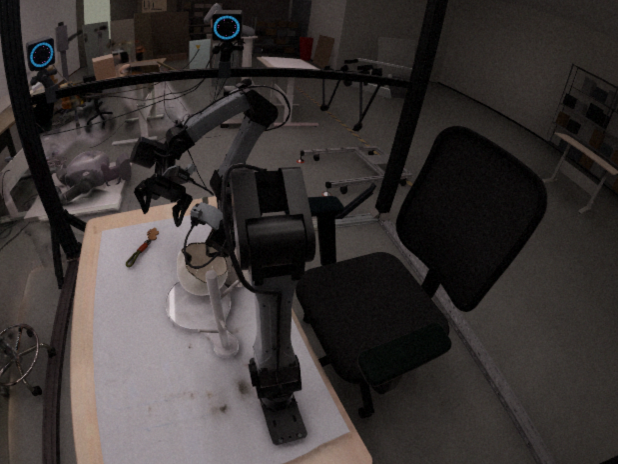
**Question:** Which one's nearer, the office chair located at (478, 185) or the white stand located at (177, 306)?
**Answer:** The white stand.

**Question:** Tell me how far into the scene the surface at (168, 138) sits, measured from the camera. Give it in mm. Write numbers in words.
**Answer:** Seven hundred twenty millimetres.

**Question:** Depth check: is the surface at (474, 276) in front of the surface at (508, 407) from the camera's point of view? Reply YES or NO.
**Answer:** YES.

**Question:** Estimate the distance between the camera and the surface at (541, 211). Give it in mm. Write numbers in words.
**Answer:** Six hundred sixty millimetres.

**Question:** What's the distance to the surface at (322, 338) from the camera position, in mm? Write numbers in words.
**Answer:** Nine hundred thirty-nine millimetres.

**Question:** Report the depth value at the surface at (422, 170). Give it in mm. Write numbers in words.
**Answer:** One thousand thirty-nine millimetres.

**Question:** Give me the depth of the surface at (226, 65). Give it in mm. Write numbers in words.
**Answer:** One thousand one hundred ninety-eight millimetres.

